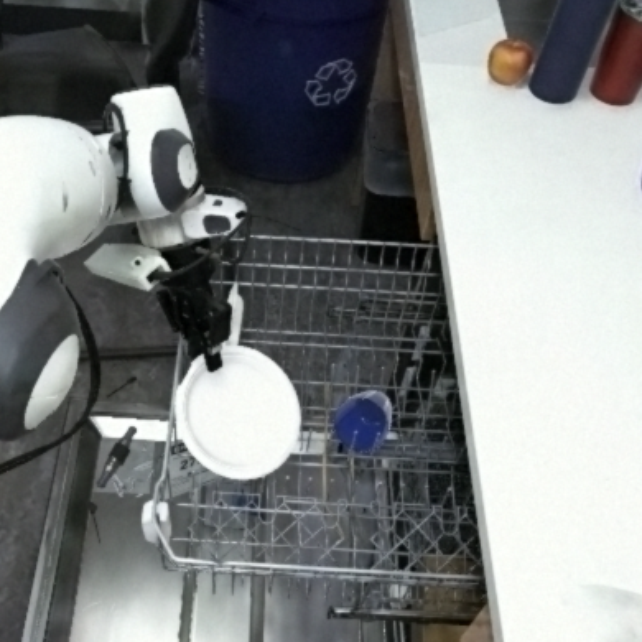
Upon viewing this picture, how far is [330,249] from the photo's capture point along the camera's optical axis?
227.5cm

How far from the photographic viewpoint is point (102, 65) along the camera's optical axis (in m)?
1.938

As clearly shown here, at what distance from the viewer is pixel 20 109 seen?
180.3 centimetres

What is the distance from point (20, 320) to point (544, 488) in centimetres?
58.1

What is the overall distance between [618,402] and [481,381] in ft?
0.491

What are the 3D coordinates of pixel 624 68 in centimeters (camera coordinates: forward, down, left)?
(124.8, -36.1, -43.1)

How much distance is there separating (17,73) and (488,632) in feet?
5.282

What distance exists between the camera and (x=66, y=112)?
5.950ft

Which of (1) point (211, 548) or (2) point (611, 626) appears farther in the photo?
(1) point (211, 548)

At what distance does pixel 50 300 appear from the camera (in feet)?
1.685

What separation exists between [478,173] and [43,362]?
31.81 inches

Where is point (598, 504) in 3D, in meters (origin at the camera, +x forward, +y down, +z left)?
(0.866, 0.185, -0.276)

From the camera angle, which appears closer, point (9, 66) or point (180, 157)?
point (180, 157)

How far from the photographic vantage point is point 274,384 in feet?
3.699

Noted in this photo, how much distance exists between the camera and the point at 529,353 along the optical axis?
0.980 meters

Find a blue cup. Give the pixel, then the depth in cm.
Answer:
[366,417], 122.6 cm

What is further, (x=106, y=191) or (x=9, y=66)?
(x=9, y=66)

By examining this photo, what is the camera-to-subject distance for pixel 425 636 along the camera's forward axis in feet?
4.242
